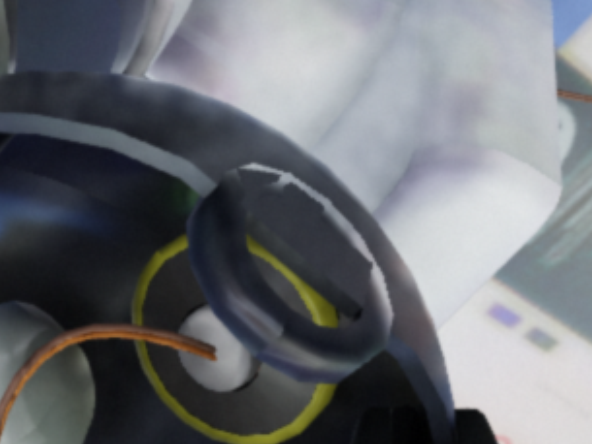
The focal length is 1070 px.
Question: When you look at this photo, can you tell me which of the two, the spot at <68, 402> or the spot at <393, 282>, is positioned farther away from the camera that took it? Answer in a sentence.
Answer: Seen from the camera, of the spot at <68, 402> and the spot at <393, 282> the further one is the spot at <68, 402>.

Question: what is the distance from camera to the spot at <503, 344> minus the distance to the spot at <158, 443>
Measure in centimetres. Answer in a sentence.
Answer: The spot at <503, 344> is farther from the camera than the spot at <158, 443> by 20.7 centimetres.

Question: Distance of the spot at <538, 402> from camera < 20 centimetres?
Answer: no

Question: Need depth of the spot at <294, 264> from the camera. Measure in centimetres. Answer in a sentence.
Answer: The spot at <294, 264> lies at roughly 10.8 centimetres from the camera.

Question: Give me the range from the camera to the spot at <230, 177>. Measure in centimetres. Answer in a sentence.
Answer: The camera is separated from the spot at <230, 177> by 10.7 centimetres.

